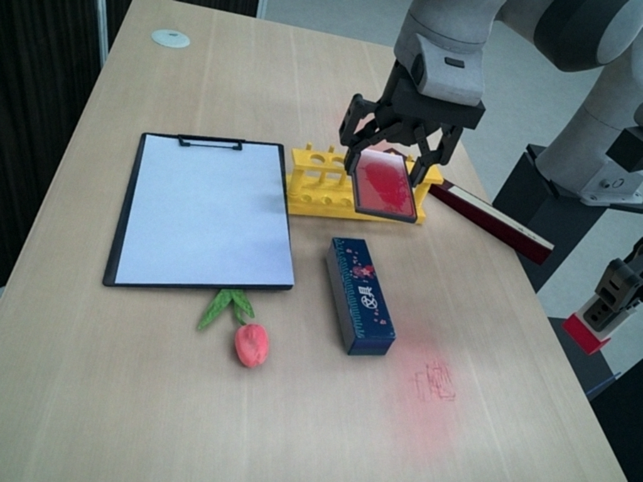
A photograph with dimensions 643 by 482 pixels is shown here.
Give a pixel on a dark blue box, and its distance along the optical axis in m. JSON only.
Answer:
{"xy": [361, 315], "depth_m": 0.600}

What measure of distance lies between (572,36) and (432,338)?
0.373 meters

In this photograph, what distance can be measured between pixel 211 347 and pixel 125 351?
8.9 cm

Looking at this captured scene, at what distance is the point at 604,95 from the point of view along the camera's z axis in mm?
903

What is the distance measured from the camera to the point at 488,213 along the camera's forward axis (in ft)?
2.763

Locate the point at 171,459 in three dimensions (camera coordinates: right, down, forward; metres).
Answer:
(-0.139, 0.201, 0.475)

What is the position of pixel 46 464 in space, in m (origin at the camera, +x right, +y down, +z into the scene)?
(-0.238, 0.194, 0.446)

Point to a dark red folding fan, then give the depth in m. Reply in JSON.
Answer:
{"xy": [532, 244], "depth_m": 0.813}

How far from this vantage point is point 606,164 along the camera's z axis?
0.939 m

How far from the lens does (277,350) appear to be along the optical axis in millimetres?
586

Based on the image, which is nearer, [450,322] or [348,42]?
[450,322]

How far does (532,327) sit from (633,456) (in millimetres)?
240

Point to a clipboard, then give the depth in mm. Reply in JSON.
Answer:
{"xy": [169, 237], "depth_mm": 655}

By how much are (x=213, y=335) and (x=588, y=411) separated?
46.6 centimetres

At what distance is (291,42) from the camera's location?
117.8 centimetres

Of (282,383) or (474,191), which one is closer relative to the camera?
(282,383)

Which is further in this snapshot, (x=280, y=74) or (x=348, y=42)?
(x=348, y=42)

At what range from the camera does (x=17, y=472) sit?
0.436 meters

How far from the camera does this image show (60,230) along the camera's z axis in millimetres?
632

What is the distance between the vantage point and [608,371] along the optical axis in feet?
4.654

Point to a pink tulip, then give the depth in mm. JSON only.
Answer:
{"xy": [257, 346], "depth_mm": 545}
